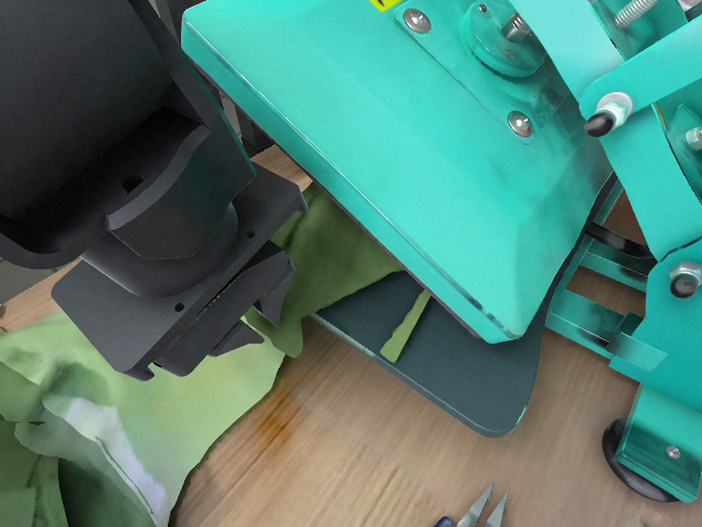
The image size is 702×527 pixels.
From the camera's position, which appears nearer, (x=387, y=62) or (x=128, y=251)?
(x=128, y=251)

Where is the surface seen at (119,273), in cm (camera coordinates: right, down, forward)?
(-8.4, 0.4, 14.3)

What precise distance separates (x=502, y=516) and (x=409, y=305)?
0.440 feet

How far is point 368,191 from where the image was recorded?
0.195 m

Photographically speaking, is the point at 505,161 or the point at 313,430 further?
the point at 313,430

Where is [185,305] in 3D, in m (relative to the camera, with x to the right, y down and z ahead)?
(-0.064, 0.016, 0.154)

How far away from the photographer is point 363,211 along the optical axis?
7.95 inches

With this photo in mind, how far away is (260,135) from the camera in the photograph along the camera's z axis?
837 mm

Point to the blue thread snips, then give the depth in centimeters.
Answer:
(473, 518), 22.6 centimeters

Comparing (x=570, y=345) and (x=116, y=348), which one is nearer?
(x=116, y=348)

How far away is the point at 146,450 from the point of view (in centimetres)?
24.3

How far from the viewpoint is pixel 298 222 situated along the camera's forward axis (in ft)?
0.905

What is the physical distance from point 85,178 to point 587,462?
0.304 m

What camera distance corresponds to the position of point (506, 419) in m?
0.217

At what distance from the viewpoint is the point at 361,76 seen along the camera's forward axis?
205 mm

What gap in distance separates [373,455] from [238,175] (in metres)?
0.199

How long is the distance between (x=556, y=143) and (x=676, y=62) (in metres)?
0.083

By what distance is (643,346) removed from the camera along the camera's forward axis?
24.7cm
